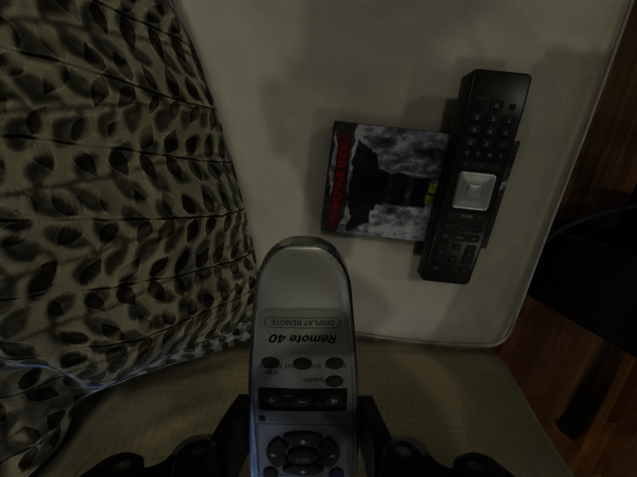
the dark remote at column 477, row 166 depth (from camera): 229 mm.
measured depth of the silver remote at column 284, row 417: 106 mm.
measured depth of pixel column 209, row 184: 235 mm.
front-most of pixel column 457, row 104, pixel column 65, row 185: Pixel column 65, row 185.
